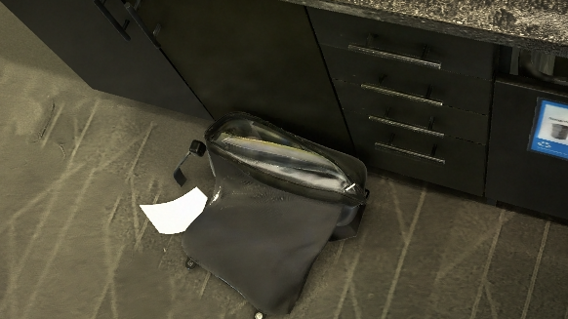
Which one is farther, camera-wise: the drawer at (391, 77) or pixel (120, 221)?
Comparing pixel (120, 221) and the drawer at (391, 77), the more distant object is pixel (120, 221).
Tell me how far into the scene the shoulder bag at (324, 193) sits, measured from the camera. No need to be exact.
Judging by eye, the shoulder bag at (324, 193) is 5 ft from the camera.
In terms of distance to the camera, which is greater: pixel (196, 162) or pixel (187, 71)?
Checking pixel (196, 162) against pixel (187, 71), the farther from the camera turns out to be pixel (196, 162).
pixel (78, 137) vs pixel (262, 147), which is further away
Comparing pixel (262, 147) and pixel (78, 137), the more distant object is pixel (78, 137).
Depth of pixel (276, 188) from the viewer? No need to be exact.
In this image, the depth of pixel (276, 188) is roughly 6 ft.
